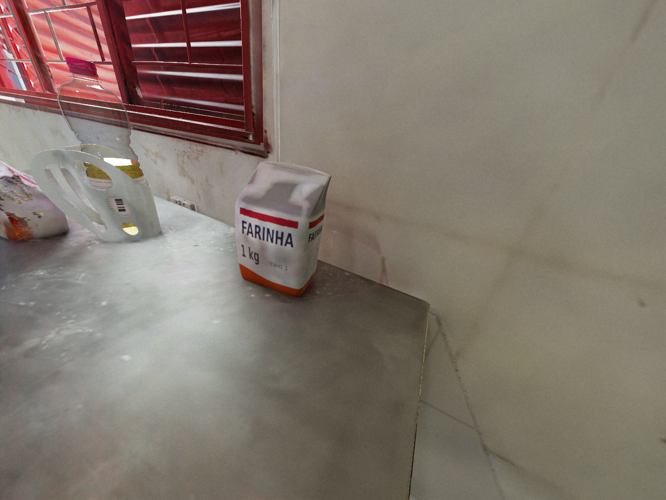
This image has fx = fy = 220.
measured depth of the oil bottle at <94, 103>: 30.2 centimeters.
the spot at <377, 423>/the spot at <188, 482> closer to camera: The spot at <188, 482>.
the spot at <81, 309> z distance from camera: 25.6 centimeters.
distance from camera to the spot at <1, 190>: 31.5 centimeters.
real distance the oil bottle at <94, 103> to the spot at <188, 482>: 45.5 centimeters.
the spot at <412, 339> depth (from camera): 28.8 centimeters.
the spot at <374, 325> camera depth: 30.0 centimeters.
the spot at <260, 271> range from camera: 31.9 centimeters.
